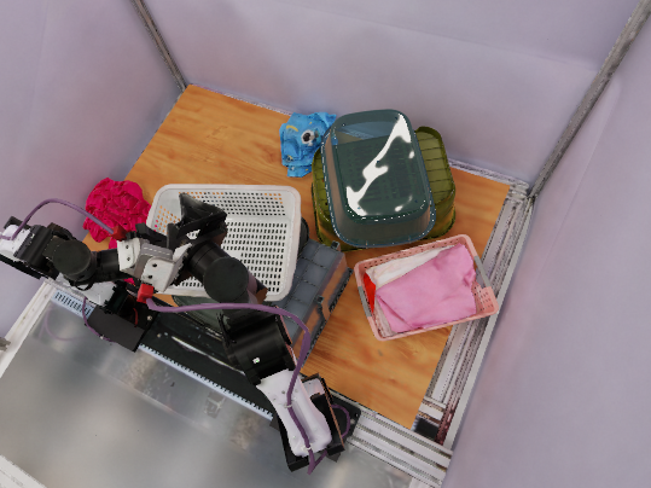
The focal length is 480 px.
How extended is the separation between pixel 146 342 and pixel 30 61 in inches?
30.89

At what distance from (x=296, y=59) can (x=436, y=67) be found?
39.6 cm

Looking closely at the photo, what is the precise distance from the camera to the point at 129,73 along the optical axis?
1460mm

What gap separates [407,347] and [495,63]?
0.68 meters

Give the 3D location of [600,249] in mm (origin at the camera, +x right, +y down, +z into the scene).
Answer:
(330, 7, 621)

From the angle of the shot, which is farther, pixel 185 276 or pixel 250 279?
pixel 185 276

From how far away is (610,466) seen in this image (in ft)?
1.22

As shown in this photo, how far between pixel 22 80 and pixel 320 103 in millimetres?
815

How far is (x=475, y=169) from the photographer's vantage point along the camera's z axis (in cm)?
143.4

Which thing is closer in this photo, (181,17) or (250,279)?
(250,279)

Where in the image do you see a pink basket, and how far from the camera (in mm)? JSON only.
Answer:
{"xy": [466, 242], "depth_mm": 1237}

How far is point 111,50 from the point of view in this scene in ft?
4.47

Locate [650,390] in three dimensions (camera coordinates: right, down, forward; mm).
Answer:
(223, 102, 360)

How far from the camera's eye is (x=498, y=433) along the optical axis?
0.77m

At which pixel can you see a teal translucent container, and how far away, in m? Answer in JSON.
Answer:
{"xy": [355, 167], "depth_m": 1.156}

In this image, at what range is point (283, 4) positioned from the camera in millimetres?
1173

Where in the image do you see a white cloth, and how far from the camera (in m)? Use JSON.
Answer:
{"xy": [410, 263], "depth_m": 1.260}

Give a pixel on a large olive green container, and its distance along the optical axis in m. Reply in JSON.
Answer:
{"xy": [432, 144], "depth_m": 1.278}

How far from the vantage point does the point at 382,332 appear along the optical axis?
121.6cm

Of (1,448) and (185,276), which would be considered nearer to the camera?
(185,276)

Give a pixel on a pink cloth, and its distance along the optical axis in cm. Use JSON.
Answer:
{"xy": [435, 305], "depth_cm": 121.8}

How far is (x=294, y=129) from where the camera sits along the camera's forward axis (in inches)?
59.13
